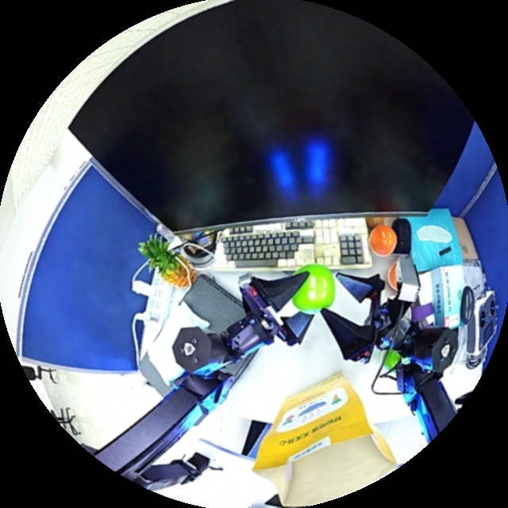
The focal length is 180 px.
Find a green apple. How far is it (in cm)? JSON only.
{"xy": [325, 297], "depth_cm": 22.9}
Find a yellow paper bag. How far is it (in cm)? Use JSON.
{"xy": [321, 442], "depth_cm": 9.4}
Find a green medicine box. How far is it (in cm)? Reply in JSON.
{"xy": [443, 284], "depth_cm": 22.6}
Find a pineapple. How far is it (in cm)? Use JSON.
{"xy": [172, 276], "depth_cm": 46.4}
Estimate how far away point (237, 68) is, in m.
0.107
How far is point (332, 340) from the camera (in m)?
0.365
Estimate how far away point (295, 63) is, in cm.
9.8
